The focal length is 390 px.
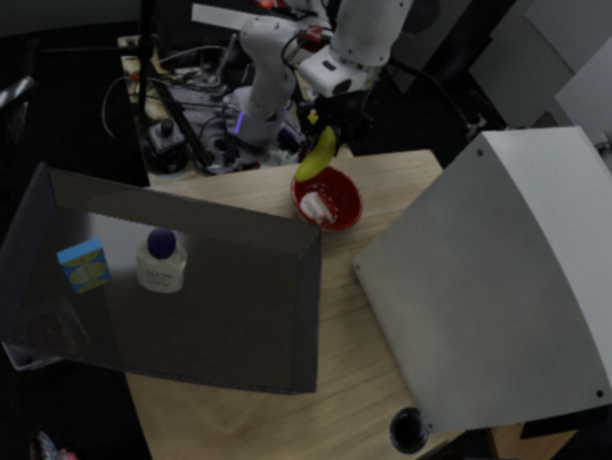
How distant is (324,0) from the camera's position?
51.6cm

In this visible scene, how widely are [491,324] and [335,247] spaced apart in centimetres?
37.6

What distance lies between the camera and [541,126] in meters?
1.902

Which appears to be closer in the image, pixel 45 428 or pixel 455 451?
pixel 455 451

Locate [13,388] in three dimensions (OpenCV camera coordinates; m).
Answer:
(-1.190, 0.650, 1.199)

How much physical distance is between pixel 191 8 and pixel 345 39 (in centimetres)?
104.7

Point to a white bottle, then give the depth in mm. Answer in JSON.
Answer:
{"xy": [153, 267], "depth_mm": 537}

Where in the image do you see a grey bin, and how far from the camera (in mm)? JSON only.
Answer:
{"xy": [249, 332], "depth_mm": 664}

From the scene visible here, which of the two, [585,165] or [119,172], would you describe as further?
[119,172]

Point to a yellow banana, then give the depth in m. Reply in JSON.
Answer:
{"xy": [327, 140], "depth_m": 0.687}

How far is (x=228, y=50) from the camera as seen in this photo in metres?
1.161

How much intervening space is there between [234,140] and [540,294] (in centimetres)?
94.5

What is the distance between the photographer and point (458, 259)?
22.01 inches

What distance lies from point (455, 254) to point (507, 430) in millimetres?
913

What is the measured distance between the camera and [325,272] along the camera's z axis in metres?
0.779

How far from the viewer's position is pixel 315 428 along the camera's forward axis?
624mm

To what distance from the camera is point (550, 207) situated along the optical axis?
18.06 inches

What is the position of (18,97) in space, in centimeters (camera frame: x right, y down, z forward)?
(-47.0, -22.3, 50.0)

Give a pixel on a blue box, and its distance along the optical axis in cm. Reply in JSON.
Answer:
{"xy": [76, 259], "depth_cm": 49.3}

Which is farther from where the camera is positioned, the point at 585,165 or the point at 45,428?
the point at 45,428

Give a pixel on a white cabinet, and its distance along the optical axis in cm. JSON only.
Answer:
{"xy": [487, 246], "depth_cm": 50.6}

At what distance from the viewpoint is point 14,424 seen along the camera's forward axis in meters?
1.133
